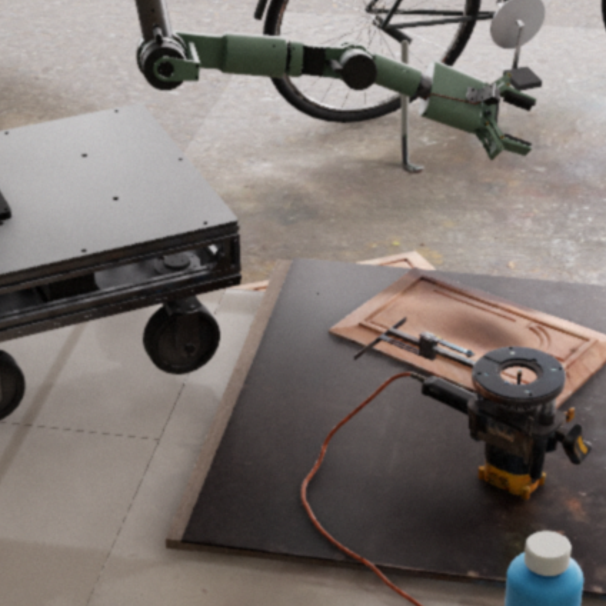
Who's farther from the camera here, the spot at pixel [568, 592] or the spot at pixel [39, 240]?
The spot at pixel [39, 240] is the farther one.
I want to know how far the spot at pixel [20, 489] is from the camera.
That's 9.8 ft.
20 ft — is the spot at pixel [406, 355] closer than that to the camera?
Yep
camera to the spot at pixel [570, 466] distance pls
9.8 ft from the camera.
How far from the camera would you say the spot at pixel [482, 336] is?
I'd estimate 10.8 ft.
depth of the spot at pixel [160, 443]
About 10.2 ft from the camera.
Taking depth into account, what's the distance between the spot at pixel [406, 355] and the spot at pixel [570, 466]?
roughly 1.5 ft
